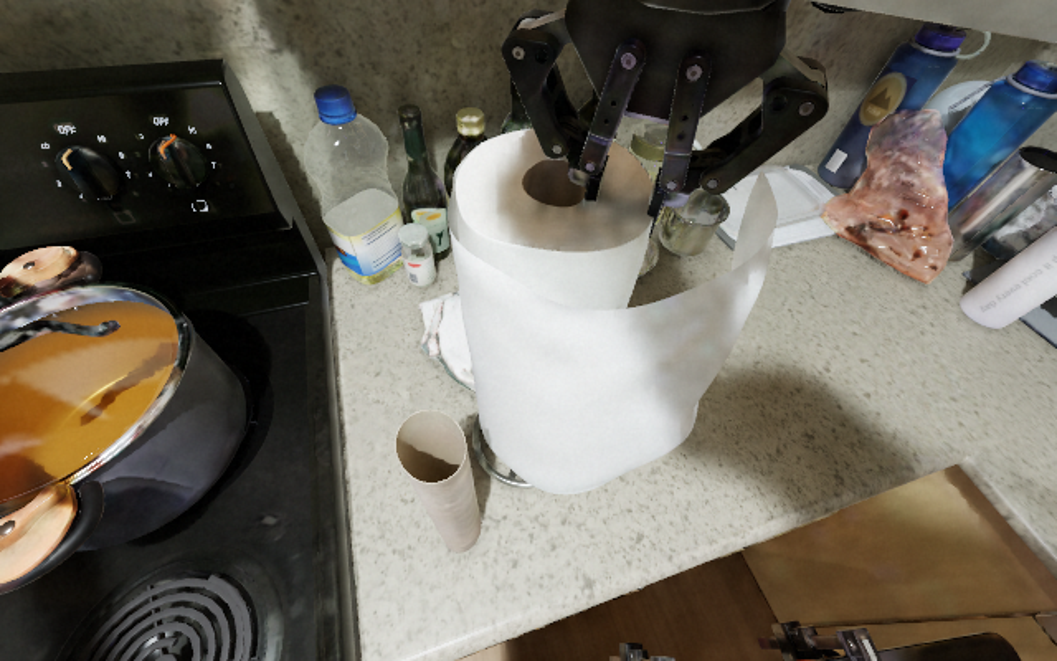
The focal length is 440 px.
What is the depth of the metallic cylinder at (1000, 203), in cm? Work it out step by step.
Actual size ≈ 7.4 cm
Edge pixels: (984, 183), (1013, 219)
Apparent size = √((1013 - 984)² + (219 - 183)²) = 46 px
Depth = focal length × actual size / apparent size = 440 × 7.4 / 46 = 70.8 cm
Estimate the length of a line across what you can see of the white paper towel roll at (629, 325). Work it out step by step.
Actual size ≈ 18.4 cm
Edge pixels: (459, 294), (734, 344)
Apparent size = √((734 - 459)² + (344 - 294)²) = 280 px
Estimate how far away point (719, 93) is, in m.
0.178
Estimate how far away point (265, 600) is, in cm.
41.0
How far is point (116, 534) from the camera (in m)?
0.396
